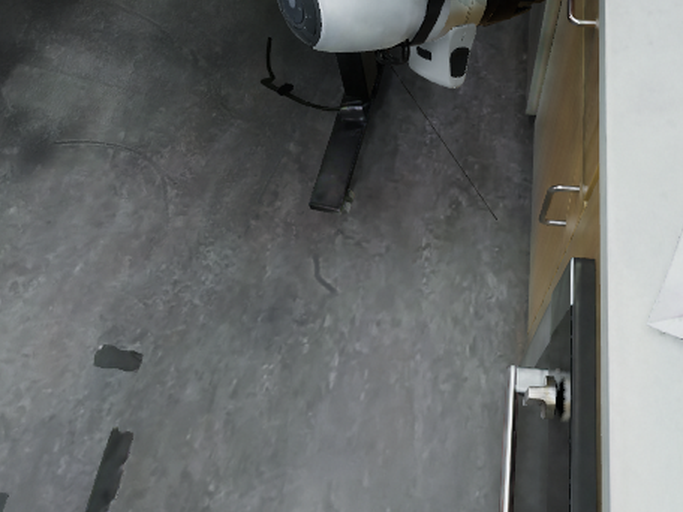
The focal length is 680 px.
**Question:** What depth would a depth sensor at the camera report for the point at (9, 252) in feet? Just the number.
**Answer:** 5.2

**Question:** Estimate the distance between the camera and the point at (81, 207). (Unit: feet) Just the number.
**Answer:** 5.2

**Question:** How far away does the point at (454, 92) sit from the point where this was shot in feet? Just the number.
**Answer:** 5.1

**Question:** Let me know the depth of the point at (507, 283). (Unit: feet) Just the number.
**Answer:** 4.5

